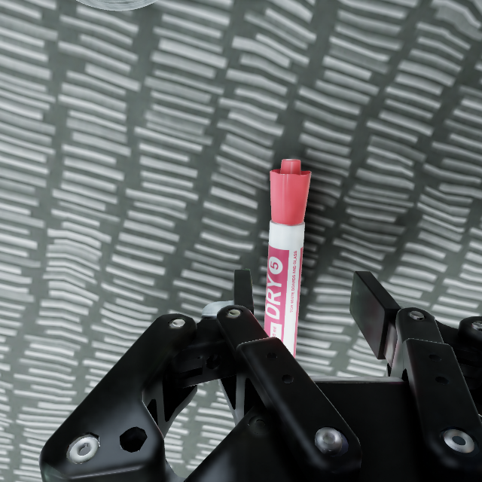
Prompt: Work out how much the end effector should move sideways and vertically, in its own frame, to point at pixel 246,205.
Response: 1.0 inches left, 1.4 inches up

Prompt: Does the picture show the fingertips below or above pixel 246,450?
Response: above

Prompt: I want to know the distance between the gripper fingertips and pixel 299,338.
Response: about 1.9 inches

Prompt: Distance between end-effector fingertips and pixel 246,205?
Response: about 1.8 inches

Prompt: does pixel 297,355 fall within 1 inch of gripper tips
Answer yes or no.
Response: no

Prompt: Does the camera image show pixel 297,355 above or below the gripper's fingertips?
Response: below

